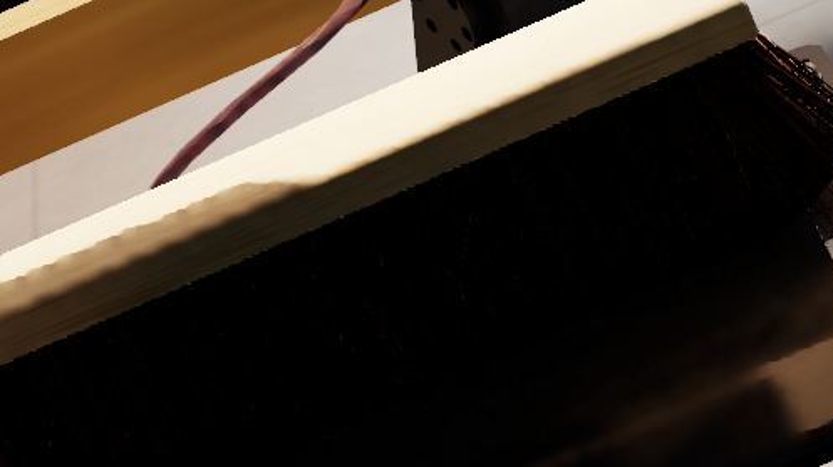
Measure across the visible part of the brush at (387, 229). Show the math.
Physical size ≈ 6.9 cm
Endpoints: (336, 110), (453, 379)
Size in the image = √((453 − 336)² + (379 − 110)²) = 293 px
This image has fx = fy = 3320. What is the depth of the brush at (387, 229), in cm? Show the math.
Distance from the camera = focal length × physical size / size in the image = 3320 × 6.9 / 293 = 78.2 cm
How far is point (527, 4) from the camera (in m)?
1.176
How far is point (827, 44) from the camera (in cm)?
284.0
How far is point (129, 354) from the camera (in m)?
0.758
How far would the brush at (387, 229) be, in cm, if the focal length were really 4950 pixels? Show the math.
Distance from the camera = focal length × physical size / size in the image = 4950 × 6.9 / 293 = 116.6 cm
